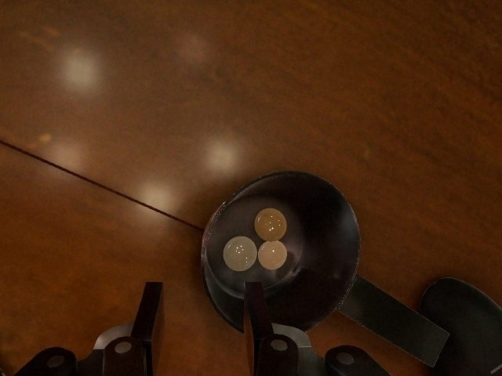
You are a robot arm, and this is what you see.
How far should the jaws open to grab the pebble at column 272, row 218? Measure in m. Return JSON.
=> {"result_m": 0.019}
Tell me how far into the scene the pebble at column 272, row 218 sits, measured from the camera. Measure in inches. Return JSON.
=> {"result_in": 10.0}
